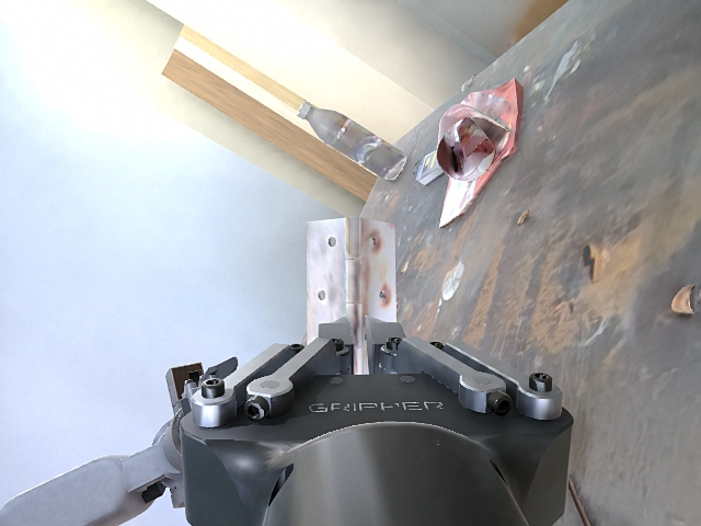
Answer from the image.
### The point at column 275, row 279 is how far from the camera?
The point at column 275, row 279 sits about 220 cm away.

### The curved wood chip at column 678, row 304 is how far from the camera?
The curved wood chip at column 678, row 304 sits about 29 cm away.

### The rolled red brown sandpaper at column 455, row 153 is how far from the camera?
The rolled red brown sandpaper at column 455, row 153 sits about 69 cm away.

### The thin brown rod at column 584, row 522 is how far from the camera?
The thin brown rod at column 584, row 522 sits about 28 cm away.

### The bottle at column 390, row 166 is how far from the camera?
The bottle at column 390, row 166 sits about 97 cm away.

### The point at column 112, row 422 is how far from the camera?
The point at column 112, row 422 sits about 192 cm away.

